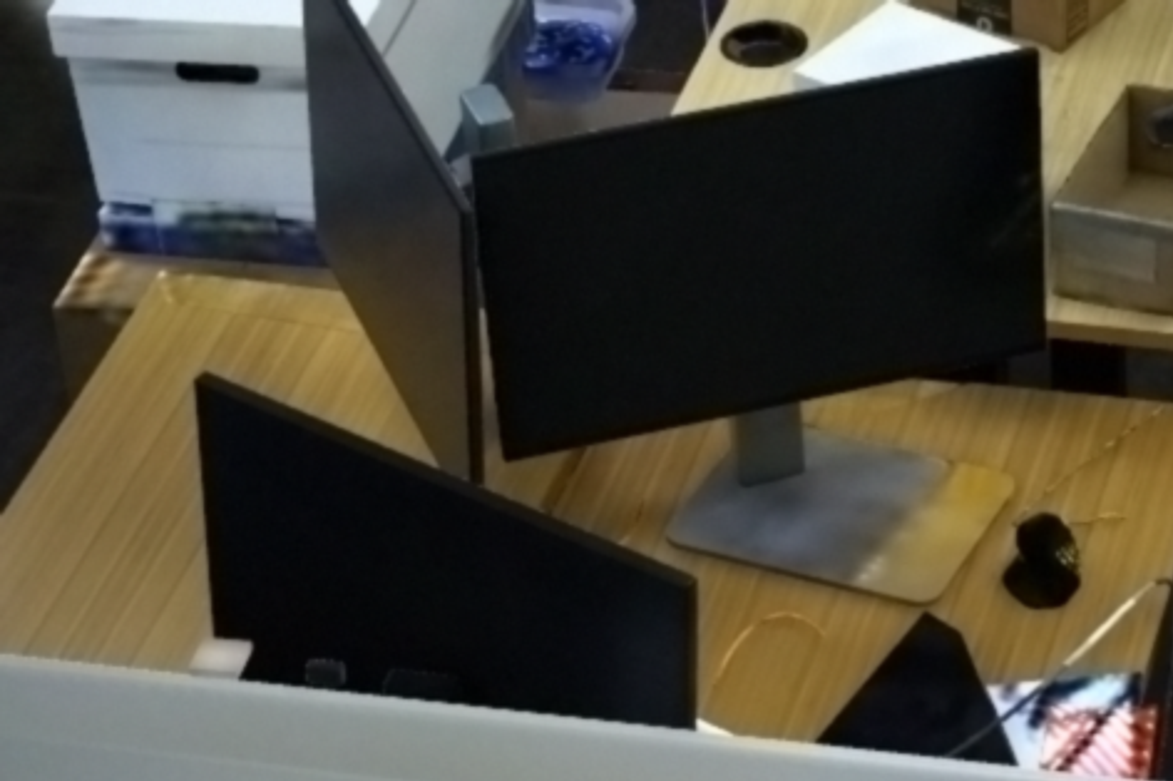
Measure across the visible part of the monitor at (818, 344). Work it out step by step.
Physical span ≈ 52.7 cm
Edges: (494, 381), (1046, 319)
Span in the image = √((1046 − 494)² + (381 − 319)²) = 555 px
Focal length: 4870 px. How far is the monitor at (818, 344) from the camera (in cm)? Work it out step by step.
Distance = focal length × physical span / span in the image = 4870 × 52.7 / 555 = 462.4 cm
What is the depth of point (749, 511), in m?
4.64
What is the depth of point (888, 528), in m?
4.61
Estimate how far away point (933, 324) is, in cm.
452.5
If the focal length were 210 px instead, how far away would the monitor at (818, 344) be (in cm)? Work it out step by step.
Distance = focal length × physical span / span in the image = 210 × 52.7 / 555 = 19.9 cm
